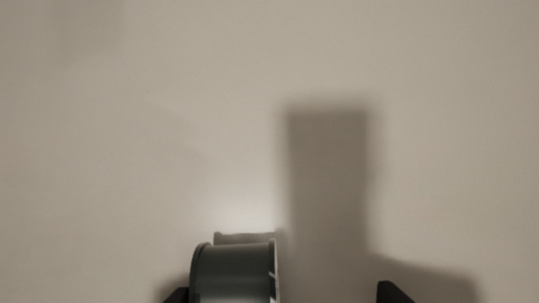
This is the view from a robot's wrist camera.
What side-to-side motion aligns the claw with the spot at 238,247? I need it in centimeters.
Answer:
Probably 1 centimeter left.
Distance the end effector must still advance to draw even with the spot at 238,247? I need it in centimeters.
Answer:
Approximately 1 centimeter.
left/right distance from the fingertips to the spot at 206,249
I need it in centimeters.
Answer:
2 centimeters left.
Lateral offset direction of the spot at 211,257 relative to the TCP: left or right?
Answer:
Left!
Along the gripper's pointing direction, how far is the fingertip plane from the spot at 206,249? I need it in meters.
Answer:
Roughly 0.01 meters ahead of the tips.
